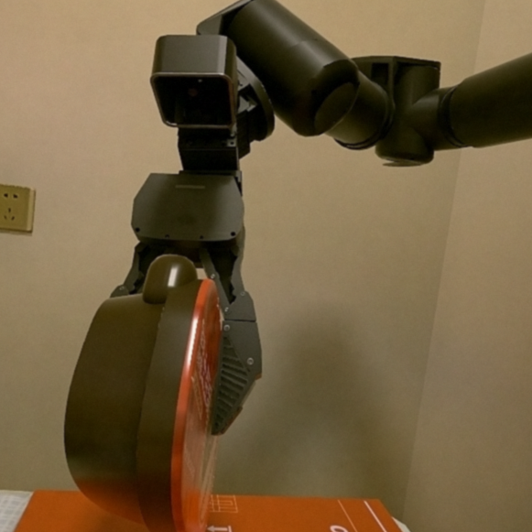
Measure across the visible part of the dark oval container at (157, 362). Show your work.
Real size ~ 13.0 cm
Opposite edges: (130, 519), (162, 255)
Size in pixels = sqrt((162 - 130)**2 + (519 - 255)**2) = 266 px
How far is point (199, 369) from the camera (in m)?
0.21
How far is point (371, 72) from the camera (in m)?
0.56
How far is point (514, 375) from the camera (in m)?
1.08
